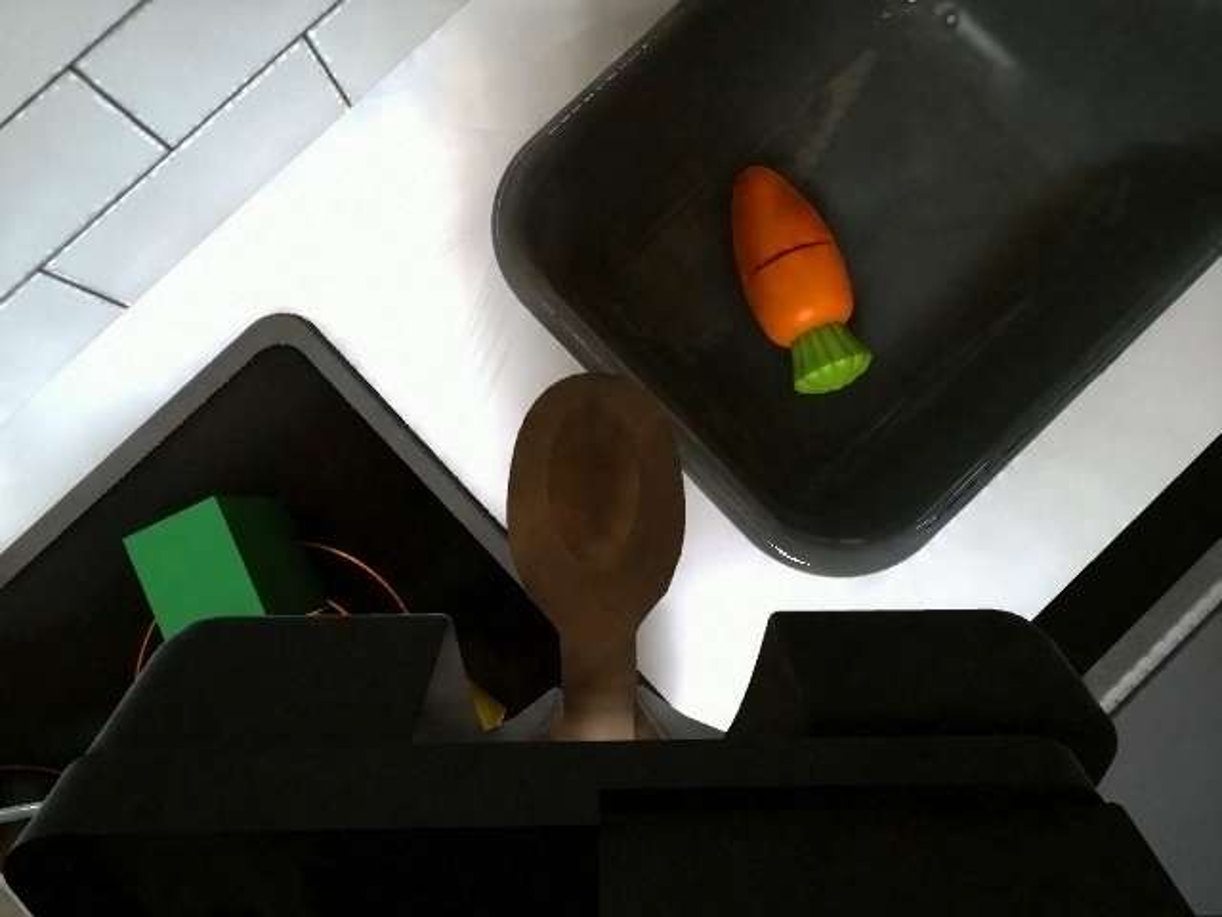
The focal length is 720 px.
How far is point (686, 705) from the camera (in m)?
0.22
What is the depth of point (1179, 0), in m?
0.24
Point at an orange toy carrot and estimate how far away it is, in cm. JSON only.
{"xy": [774, 207], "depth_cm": 26.0}
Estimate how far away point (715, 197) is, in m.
0.29
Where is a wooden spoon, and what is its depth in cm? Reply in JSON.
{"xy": [623, 476], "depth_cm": 14.6}
